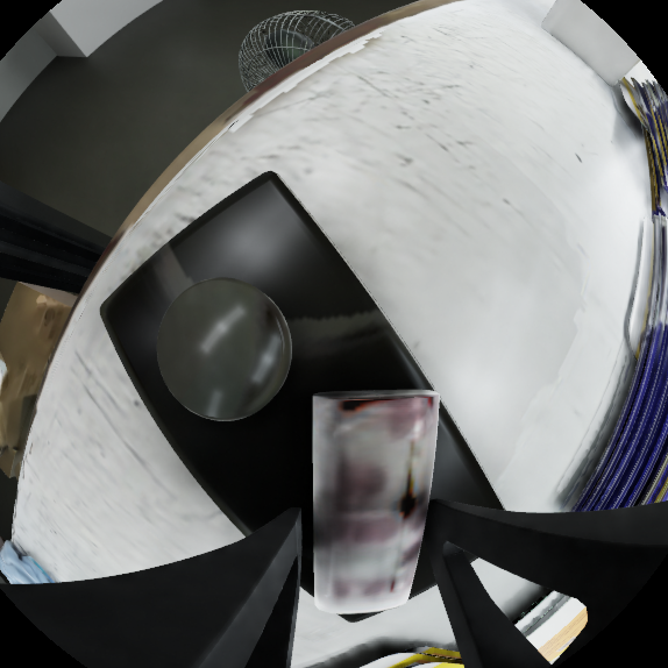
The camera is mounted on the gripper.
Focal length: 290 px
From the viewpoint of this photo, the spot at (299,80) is 3.3 in away.
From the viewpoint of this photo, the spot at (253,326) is 2.5 in away.
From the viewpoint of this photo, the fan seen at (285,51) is 15.0 in away.
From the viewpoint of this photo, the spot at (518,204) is 3.4 in away.
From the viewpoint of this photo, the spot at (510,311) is 3.3 in away.
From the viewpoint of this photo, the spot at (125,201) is 32.6 in away.
